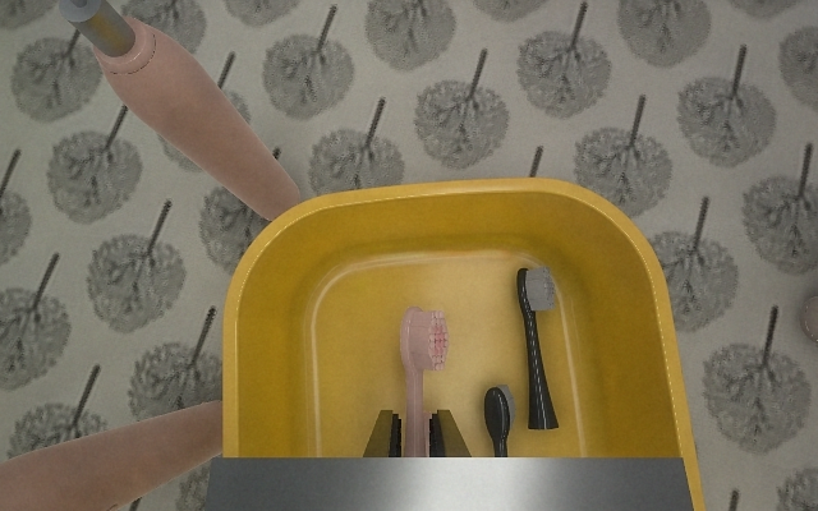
Give the two-axis move, ignoring depth, that centers the gripper on the pink toothbrush at pixel (242, 161).
Answer: That's 0.063 m left and 0.100 m up.
How far must the end effector move forward until its tips are level with the pink toothbrush at pixel (242, 161)?
Answer: Approx. 0.007 m.
